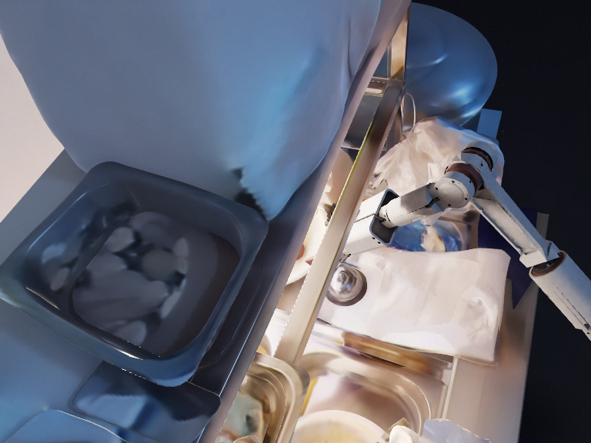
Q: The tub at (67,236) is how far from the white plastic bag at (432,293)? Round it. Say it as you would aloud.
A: sixty-four centimetres
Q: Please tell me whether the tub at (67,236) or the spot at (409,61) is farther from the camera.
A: the spot at (409,61)
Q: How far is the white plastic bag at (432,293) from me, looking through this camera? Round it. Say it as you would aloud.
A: eighty-four centimetres
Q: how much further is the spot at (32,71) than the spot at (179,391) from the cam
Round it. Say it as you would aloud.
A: five centimetres
